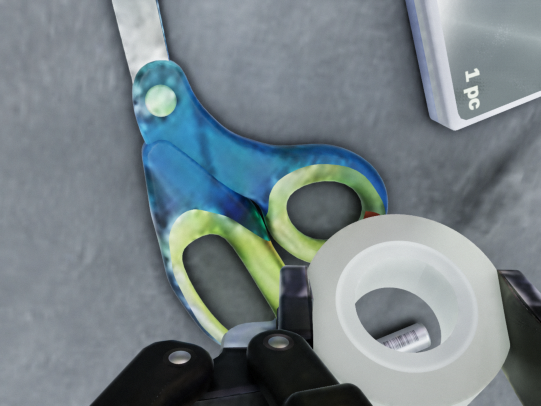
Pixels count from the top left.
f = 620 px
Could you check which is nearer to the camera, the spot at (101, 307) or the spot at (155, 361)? The spot at (155, 361).
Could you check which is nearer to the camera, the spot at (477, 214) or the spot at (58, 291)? The spot at (58, 291).
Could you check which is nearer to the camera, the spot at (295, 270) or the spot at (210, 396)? The spot at (210, 396).
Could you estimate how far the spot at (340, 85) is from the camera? 0.222 meters.
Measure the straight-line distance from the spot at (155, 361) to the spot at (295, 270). 0.054 meters.
